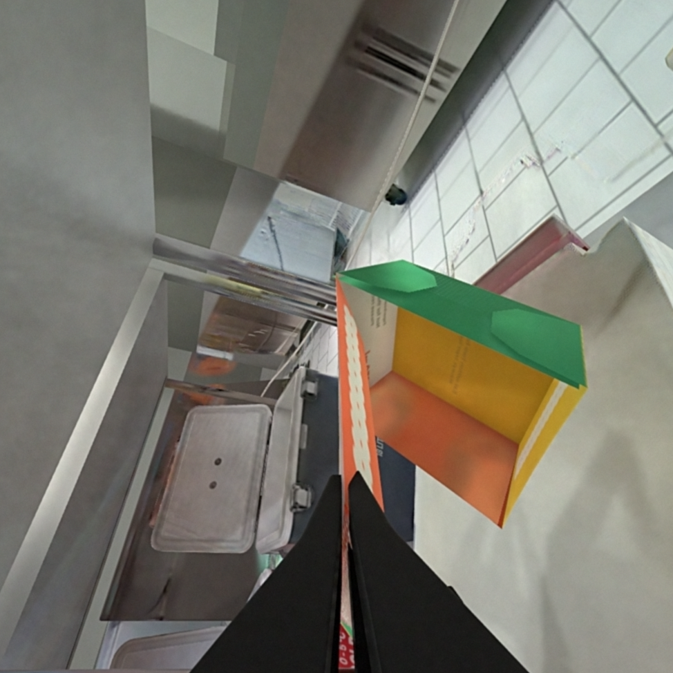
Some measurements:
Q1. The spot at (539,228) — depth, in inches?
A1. 14.8 inches.

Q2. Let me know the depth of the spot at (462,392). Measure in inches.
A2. 8.3 inches.

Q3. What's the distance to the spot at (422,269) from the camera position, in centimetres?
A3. 18.2 centimetres.

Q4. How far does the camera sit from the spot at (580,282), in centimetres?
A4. 29.5 centimetres.

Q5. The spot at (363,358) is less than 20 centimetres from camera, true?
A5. Yes.

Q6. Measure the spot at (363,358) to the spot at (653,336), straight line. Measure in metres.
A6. 0.207 metres.

